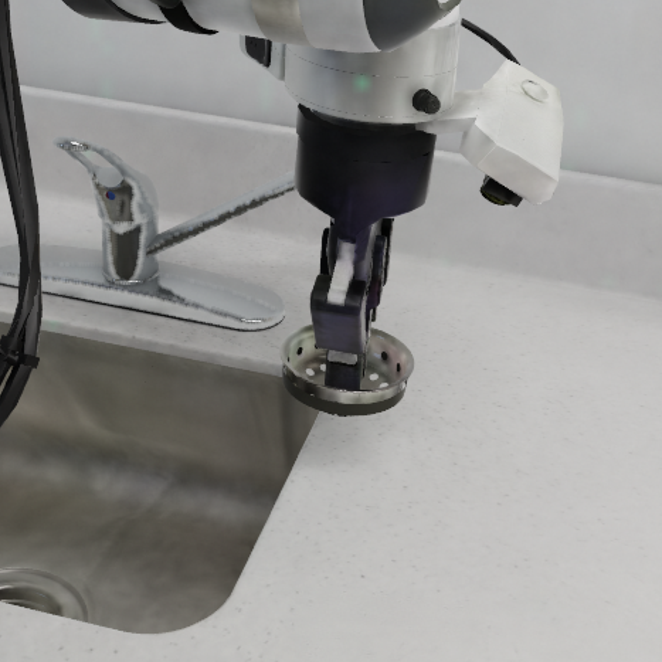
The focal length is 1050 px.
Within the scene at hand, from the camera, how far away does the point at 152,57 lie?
90.8cm

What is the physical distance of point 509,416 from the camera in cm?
72.7

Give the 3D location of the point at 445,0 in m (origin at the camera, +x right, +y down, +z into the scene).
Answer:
(0.046, -0.134, 0.418)

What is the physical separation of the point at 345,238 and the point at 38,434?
43.1cm

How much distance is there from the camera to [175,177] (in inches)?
37.23

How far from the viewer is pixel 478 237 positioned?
897 millimetres

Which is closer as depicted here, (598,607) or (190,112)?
(598,607)

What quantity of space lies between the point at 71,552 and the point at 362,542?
293 mm

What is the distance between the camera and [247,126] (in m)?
0.903

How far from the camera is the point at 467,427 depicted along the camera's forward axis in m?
0.713

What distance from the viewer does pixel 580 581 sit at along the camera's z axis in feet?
1.941

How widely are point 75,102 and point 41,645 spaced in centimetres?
54.5

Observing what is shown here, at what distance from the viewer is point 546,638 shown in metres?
0.554

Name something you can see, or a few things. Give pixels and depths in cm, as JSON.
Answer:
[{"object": "faucet base plate", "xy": [182, 292], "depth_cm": 81.5}, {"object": "chrome faucet lever handle", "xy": [135, 200], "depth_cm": 77.8}, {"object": "sink drain strainer", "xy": [301, 345], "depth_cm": 65.5}]

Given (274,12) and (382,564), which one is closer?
(274,12)

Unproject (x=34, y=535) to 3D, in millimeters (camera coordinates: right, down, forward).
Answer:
(-227, 156, 819)

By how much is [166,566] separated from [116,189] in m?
0.283

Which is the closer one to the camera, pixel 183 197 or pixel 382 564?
pixel 382 564
